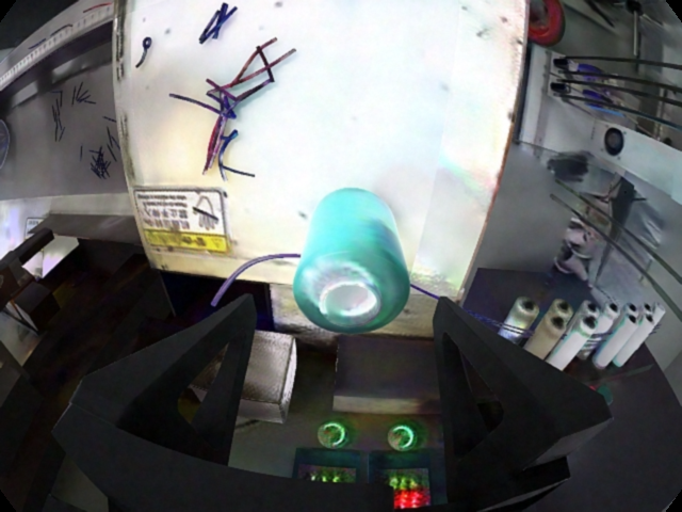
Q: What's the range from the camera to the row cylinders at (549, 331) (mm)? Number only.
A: 163
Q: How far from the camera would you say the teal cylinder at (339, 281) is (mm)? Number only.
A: 113
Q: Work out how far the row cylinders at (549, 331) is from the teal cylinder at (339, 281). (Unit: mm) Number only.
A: 165
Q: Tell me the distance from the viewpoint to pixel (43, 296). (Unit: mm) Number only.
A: 193
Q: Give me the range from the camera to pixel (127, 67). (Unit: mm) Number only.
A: 119
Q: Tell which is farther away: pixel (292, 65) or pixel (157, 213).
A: pixel (157, 213)
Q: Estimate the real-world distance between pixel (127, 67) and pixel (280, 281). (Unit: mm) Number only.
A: 191
